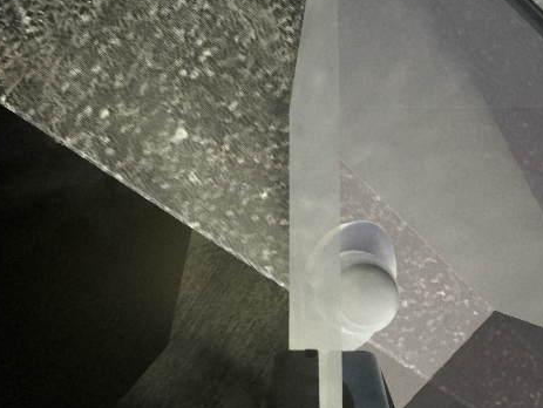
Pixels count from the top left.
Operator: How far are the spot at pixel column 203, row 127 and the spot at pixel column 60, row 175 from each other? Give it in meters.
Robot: 0.175
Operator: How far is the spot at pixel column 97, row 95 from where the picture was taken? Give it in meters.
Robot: 0.252
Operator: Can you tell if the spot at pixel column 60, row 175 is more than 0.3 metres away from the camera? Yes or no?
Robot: yes
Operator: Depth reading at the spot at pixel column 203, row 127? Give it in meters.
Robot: 0.251
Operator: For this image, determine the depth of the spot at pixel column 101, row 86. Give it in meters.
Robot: 0.252
